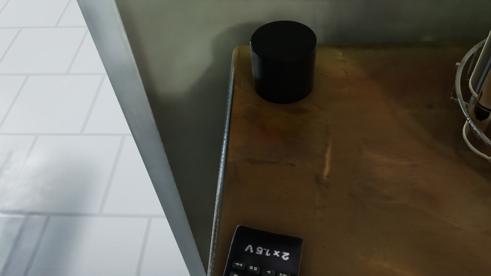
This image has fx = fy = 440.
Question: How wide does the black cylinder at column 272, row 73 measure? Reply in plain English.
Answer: About 5.2 cm.

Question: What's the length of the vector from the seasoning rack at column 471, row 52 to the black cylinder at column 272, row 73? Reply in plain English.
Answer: Around 15.0 cm, point to point.

